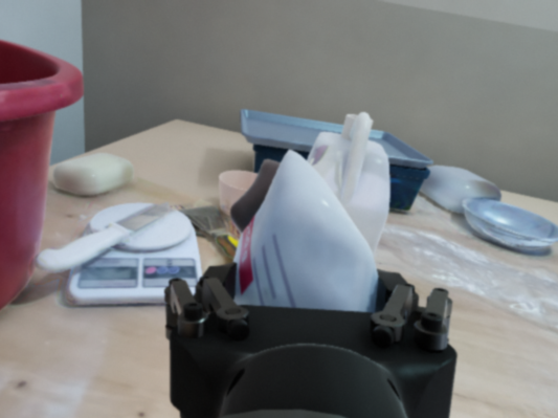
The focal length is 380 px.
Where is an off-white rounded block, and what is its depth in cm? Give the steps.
Location: (87, 168)
Opposite edges: (54, 185), (131, 164)
Apparent size = sqrt((131 - 54)**2 + (185 - 164)**2) = 80 px
True size ~ 14.6 cm
Depth = focal length * true size / apparent size = 380 * 14.6 / 80 = 69.3 cm
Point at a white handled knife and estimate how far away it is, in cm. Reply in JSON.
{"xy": [73, 249], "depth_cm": 44.5}
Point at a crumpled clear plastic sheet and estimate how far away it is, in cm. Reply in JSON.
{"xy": [437, 265], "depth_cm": 65.8}
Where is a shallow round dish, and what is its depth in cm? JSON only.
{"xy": [531, 224], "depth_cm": 91.6}
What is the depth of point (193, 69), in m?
1.329
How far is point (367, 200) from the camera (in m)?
0.432
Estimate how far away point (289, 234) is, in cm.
16.9
